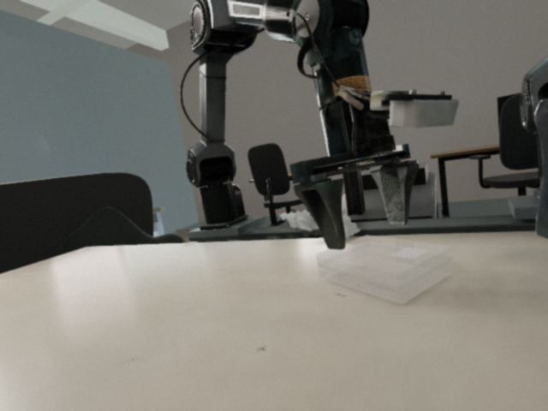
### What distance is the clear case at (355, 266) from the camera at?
303 millimeters

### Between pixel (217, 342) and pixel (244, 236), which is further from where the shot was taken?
pixel (244, 236)

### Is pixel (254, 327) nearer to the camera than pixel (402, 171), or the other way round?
pixel (254, 327)

